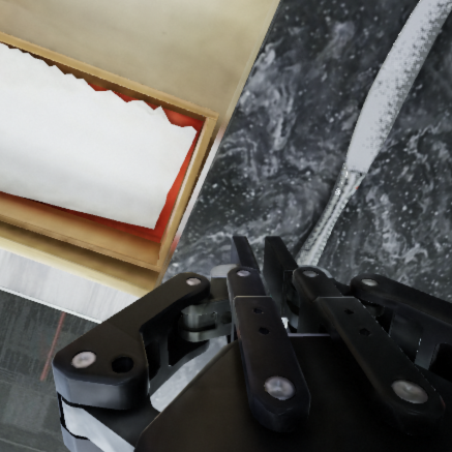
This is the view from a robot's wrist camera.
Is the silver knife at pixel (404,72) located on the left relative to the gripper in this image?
no
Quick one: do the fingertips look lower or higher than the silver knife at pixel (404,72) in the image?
lower
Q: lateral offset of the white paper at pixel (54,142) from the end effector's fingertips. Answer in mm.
167 millimeters left
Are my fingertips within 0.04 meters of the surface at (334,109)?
no
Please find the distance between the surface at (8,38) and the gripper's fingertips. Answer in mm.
251 millimeters
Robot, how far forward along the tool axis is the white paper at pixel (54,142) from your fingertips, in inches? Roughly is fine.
7 inches
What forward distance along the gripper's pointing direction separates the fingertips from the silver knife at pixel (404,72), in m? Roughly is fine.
0.05 meters
